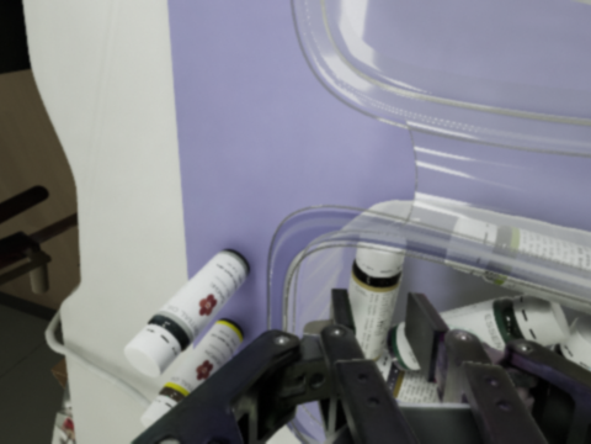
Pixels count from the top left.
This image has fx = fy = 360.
**Question:** Relative to the gripper, how far over to the left or right is the white cable, in cm?
**Answer:** 27.4 to the left

**Question:** I'm aiming for the bottle near 190,300: left or right from here?
**Answer:** left

**Question:** If the end effector travels 0.7 cm straight along where it's pointed, does it stop short of the bottle near 190,300?
**Answer:** Yes.

**Question:** What is the vertical displacement of the white cable from the gripper axis in the tool frame, in cm?
**Answer:** 16.2 down

**Question:** How far away does the white cable sit from the point where this was shot, in cm?
**Answer:** 39.3

**Question:** Tell me whether the spot at pixel 40,57 or the spot at pixel 84,322 is closer to the end effector's fingertips.
**Answer:** spot at pixel 40,57

**Question:** Please say if the spot at pixel 85,228 is on the left or right of the tool.
**Answer:** left

